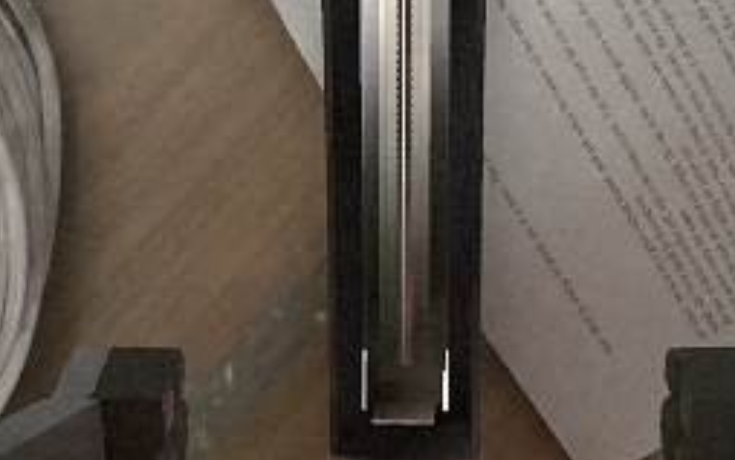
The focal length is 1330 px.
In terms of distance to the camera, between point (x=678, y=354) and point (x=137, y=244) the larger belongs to point (x=137, y=244).
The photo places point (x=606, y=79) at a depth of 11 inches.
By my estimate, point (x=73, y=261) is 13 inches from the camera.
